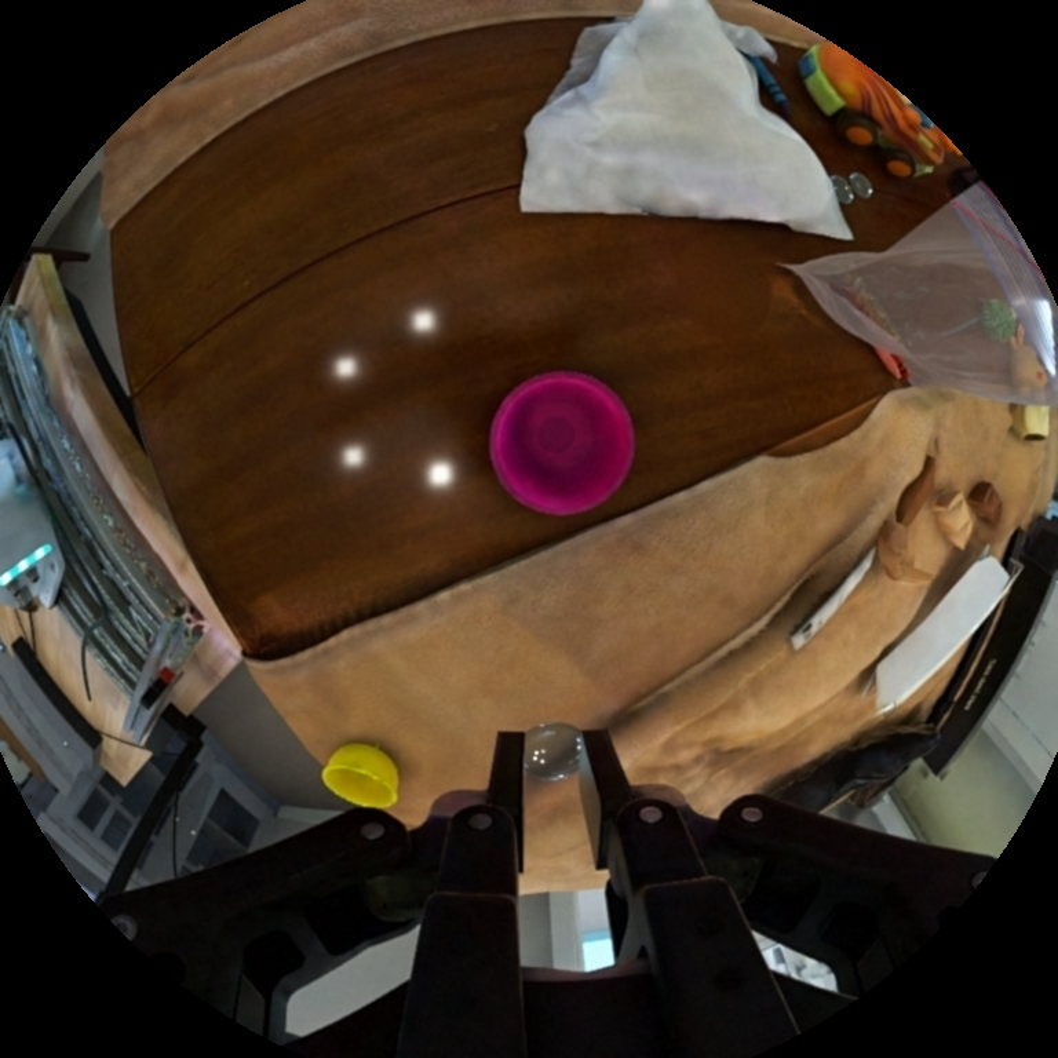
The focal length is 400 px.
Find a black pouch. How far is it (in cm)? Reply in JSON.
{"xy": [839, 766], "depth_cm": 27.2}
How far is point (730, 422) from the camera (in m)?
0.186
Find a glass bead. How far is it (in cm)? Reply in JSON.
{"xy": [557, 748], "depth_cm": 9.3}
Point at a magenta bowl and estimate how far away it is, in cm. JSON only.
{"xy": [565, 467], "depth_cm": 19.0}
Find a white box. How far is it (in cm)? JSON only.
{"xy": [925, 655], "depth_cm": 19.6}
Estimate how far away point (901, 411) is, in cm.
17.1
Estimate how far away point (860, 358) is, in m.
0.170
